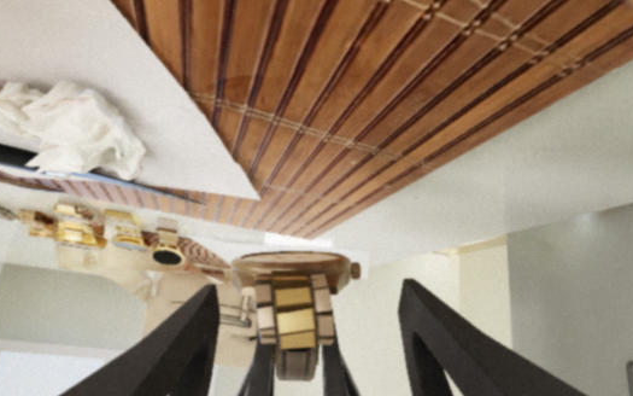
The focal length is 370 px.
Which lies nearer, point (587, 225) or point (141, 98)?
point (141, 98)

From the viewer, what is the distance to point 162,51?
0.12 metres

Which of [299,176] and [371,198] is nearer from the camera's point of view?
[299,176]

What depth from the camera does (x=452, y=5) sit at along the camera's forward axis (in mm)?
93

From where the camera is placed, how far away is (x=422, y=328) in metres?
0.09

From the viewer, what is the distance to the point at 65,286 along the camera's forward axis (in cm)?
144.7

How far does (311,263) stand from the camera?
108mm

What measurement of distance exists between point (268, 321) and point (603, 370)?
1.91 m

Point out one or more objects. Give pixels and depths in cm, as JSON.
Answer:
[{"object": "crumpled off-white chunk", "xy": [71, 129], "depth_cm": 14.0}, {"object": "gold link watch", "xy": [130, 236], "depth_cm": 43.5}, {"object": "gold mesh band watch", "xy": [164, 256], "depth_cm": 47.7}]

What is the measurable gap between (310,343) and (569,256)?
1.99 metres

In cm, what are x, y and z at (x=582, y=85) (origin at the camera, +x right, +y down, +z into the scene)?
(8.2, -3.5, 11.4)

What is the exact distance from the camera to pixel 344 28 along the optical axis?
0.342ft

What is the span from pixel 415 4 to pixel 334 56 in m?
0.03

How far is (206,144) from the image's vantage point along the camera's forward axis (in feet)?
0.59

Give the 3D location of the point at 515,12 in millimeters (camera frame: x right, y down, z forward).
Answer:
(50, -46, 93)

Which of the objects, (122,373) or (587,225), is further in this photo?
(587,225)

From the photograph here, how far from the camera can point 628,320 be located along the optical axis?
1423mm

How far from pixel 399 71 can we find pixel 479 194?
126 mm
